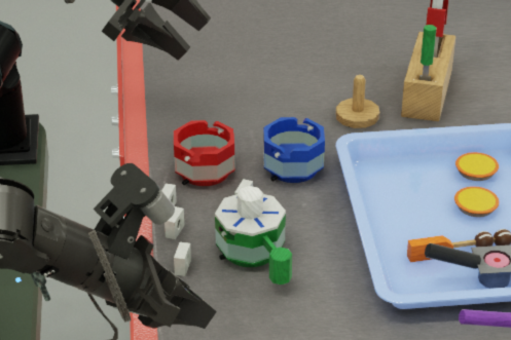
the blue octagonal container located at (288, 138) depth estimate: 1.7 m
